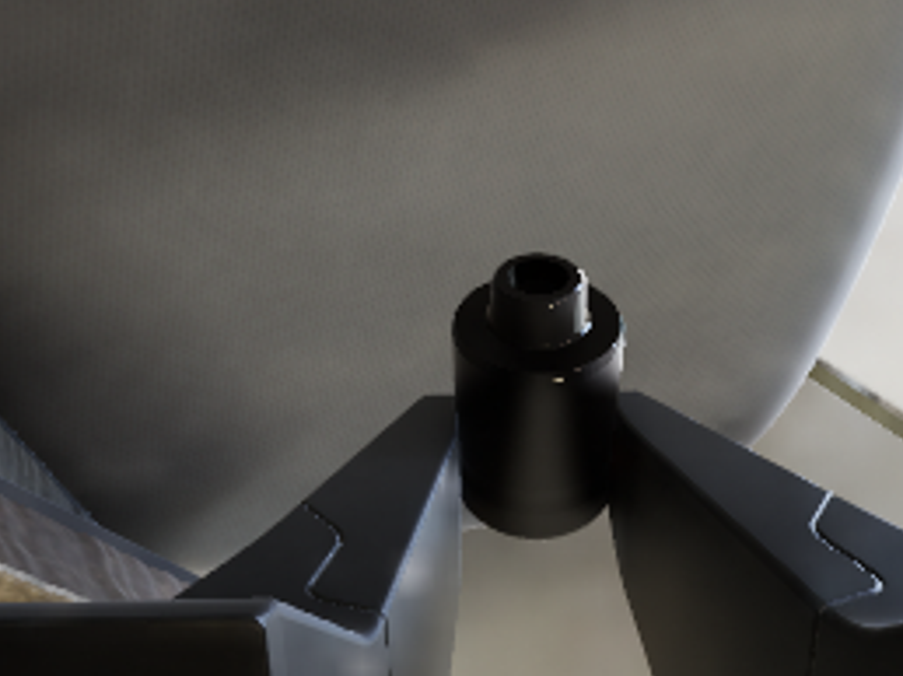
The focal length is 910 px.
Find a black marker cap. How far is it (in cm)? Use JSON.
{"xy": [547, 383], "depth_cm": 8.8}
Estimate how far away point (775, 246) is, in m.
0.235
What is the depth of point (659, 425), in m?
0.092
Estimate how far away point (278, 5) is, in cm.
15.9
